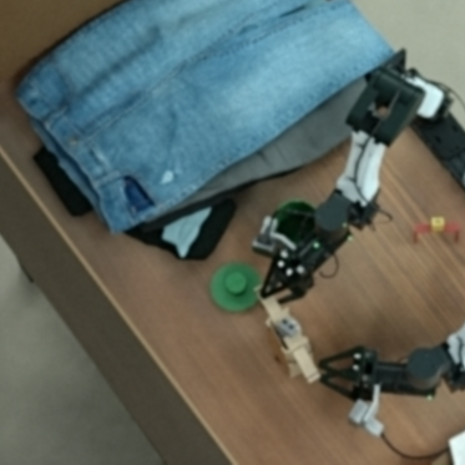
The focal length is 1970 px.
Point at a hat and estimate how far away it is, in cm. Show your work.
Position in the image: (239, 287)
Edge pixels: (236, 263), (236, 311)
Size in the image = 311 - 263 = 48 px
Physical size ~ 9.4 cm
Distance from the camera = focal length * physical size / size in the image = 1970 * 9.4 / 48 = 385.8 cm
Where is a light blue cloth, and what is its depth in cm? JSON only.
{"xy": [182, 238], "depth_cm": 365.7}
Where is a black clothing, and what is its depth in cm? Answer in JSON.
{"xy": [225, 212], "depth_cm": 370.2}
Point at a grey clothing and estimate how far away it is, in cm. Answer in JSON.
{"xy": [322, 134], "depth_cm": 376.6}
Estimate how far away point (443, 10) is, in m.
4.759
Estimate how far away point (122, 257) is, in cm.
367.4
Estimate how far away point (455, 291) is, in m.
3.657
